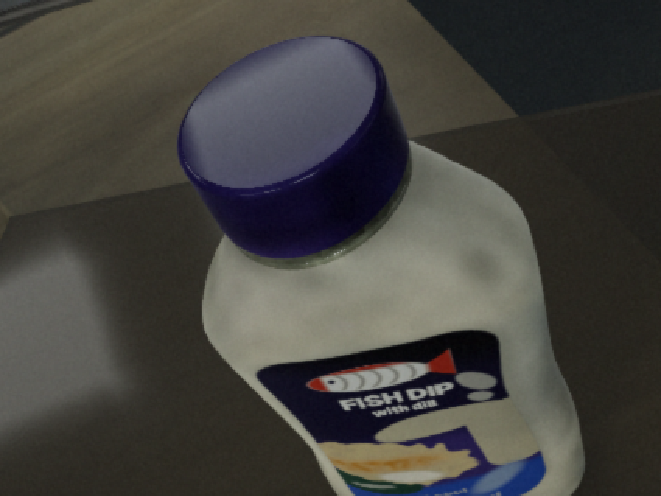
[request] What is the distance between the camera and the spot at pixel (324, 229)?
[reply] 13.4 cm.
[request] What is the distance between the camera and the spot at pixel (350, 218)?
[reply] 13.5 cm.
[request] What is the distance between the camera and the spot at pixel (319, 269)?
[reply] 14.5 cm.
